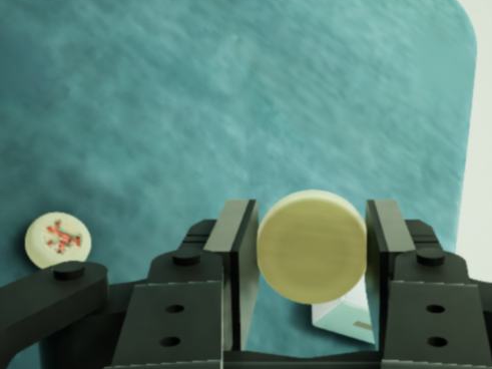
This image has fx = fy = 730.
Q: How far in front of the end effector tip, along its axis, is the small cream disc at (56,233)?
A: Roughly 0.136 m.
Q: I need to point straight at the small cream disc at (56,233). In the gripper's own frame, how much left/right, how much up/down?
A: 0.108 m to the left, 0.043 m down.
